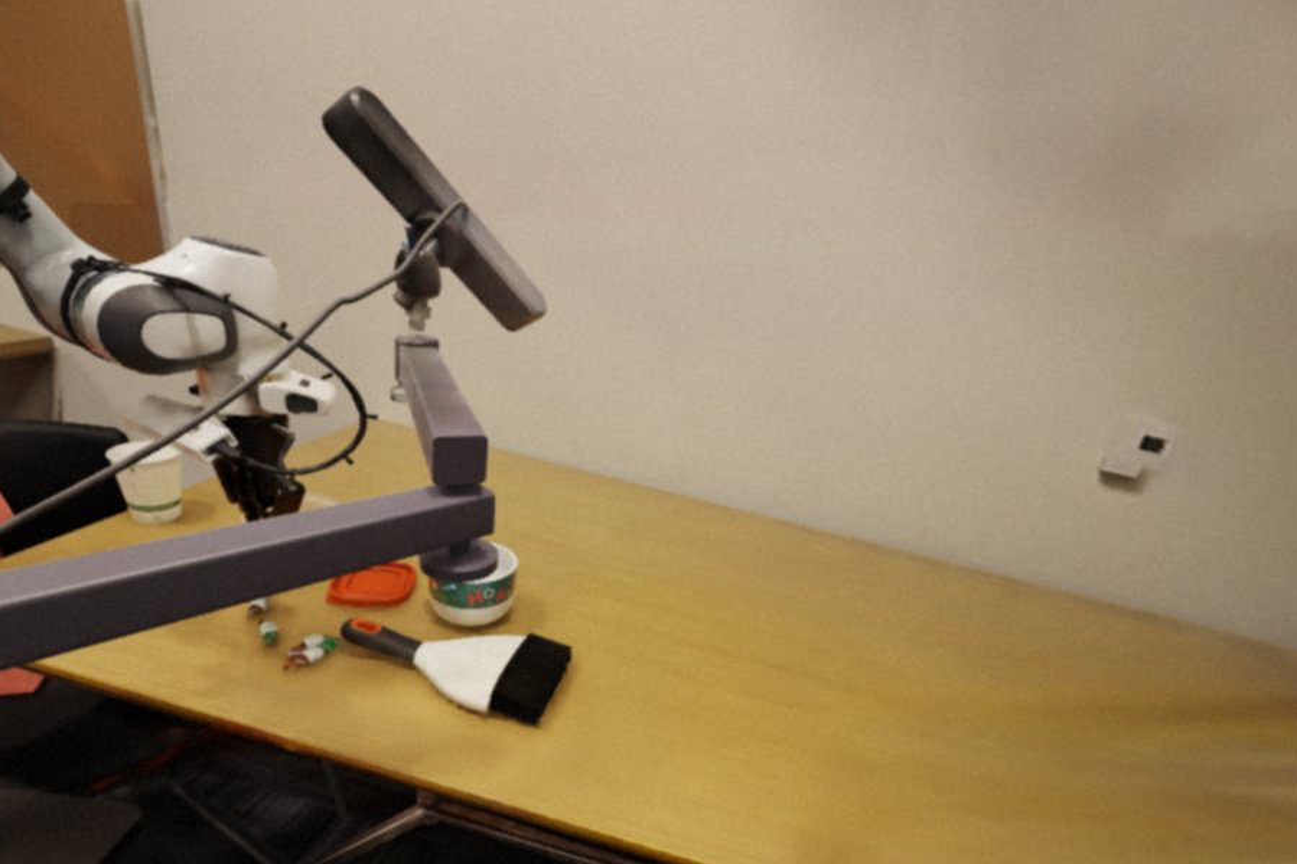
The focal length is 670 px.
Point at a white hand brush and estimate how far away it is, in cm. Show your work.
Location: (497, 677)
Edge pixels: (340, 628), (556, 686)
Span in pixels = √((556 − 340)² + (686 − 628)²) = 224 px
Real span ≈ 28.6 cm
Depth = focal length × real span ÷ span in pixels = 670 × 28.6 ÷ 224 = 85.5 cm
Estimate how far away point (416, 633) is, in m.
0.932
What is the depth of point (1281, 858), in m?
0.861
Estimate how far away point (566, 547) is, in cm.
122.1
